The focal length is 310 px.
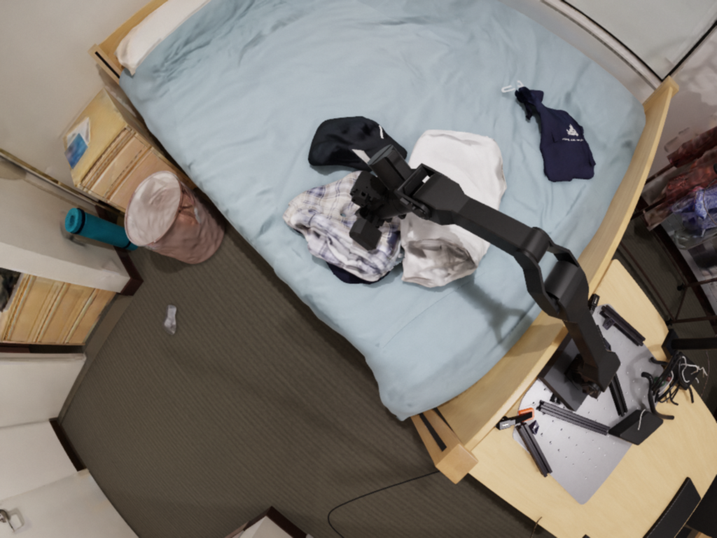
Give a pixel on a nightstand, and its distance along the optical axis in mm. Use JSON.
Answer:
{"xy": [103, 177], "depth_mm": 1089}

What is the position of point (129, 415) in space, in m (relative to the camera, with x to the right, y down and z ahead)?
(-1.488, 0.950, 1.468)

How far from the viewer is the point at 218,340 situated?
1.529 metres

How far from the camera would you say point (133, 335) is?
156.3 centimetres

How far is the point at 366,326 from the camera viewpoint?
0.705 meters

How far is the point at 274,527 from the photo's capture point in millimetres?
1197

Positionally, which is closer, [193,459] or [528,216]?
[528,216]

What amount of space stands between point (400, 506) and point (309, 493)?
0.498 meters

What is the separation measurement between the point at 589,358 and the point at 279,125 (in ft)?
3.110

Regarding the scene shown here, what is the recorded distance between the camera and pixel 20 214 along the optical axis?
0.820 m

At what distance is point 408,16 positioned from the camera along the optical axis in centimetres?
91.0

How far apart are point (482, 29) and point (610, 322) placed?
110.0cm

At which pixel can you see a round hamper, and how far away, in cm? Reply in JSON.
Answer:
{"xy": [184, 236], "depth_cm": 131.0}

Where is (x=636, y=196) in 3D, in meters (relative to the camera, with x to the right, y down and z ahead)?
(0.701, -0.183, 0.540)

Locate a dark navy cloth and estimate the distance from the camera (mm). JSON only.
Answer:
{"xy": [561, 139], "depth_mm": 693}

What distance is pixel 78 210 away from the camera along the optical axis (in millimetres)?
1100

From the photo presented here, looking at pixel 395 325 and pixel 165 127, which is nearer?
pixel 395 325

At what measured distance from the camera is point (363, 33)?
873 mm

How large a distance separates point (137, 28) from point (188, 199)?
912mm
